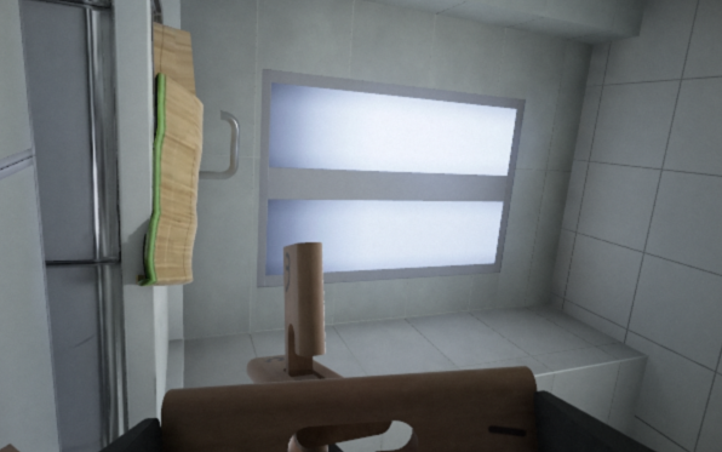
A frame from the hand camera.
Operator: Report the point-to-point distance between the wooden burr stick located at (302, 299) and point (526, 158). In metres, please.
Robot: 1.79 m.
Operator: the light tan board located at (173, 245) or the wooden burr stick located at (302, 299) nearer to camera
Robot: The wooden burr stick.
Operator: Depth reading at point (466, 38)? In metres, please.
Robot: 1.55 m.
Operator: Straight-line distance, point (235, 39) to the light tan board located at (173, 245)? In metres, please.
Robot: 0.74 m.
